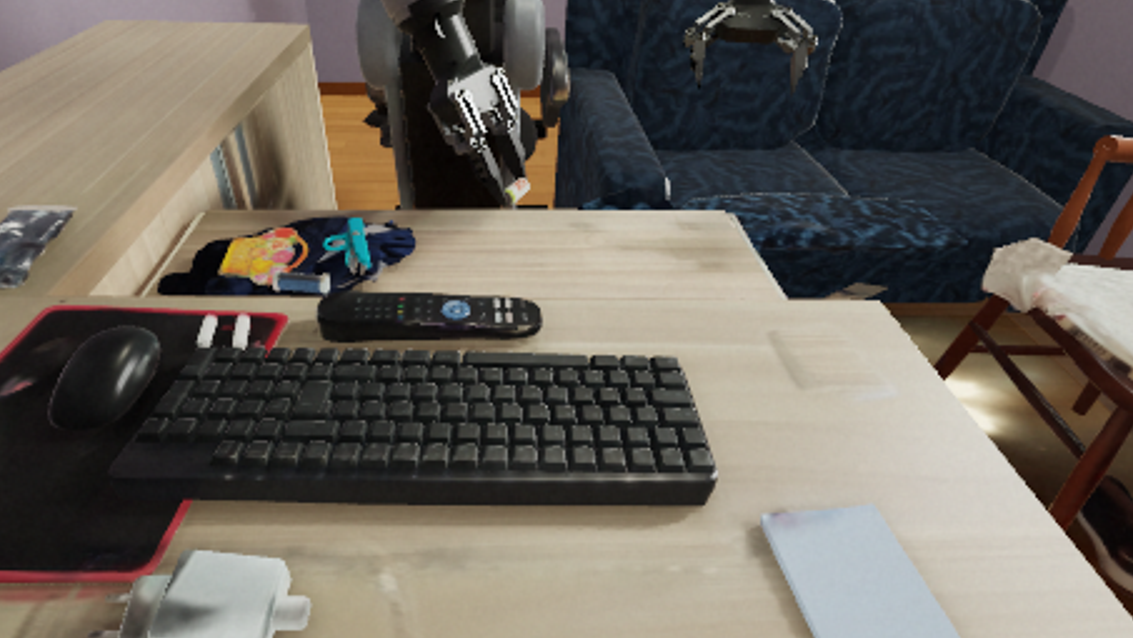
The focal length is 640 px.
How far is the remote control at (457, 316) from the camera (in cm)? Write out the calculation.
Physical span ≈ 18.9 cm
Edges: (315, 316), (542, 316)
Apparent span = 542 − 315 = 227 px
Depth = focal length × physical span / apparent span = 640 × 18.9 / 227 = 53.3 cm
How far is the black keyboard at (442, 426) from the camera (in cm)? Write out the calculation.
Physical span ≈ 37.8 cm
Edges: (140, 426), (702, 426)
Apparent span = 702 − 140 = 562 px
Depth = focal length × physical span / apparent span = 640 × 37.8 / 562 = 43.0 cm
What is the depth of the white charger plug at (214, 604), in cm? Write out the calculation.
Physical span ≈ 11.1 cm
Edges: (105, 597), (309, 611)
Apparent span = √((309 − 105)² + (611 − 597)²) = 204 px
Depth = focal length × physical span / apparent span = 640 × 11.1 / 204 = 34.8 cm
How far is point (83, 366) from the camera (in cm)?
45.6
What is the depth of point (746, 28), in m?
0.75
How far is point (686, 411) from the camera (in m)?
0.45
